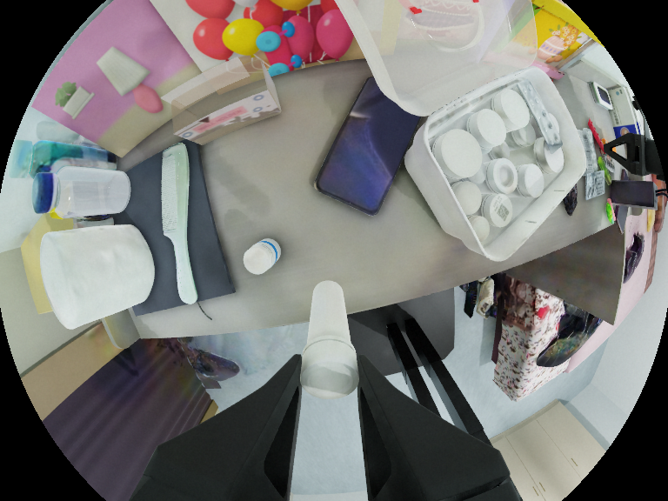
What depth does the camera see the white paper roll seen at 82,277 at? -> Approx. 5.1 inches
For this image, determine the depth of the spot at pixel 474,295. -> Approx. 49.3 inches
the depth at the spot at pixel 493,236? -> Approx. 7.7 inches
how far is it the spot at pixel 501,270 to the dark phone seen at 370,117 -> Approx. 10.3 inches
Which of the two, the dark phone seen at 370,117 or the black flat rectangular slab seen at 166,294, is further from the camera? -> The black flat rectangular slab
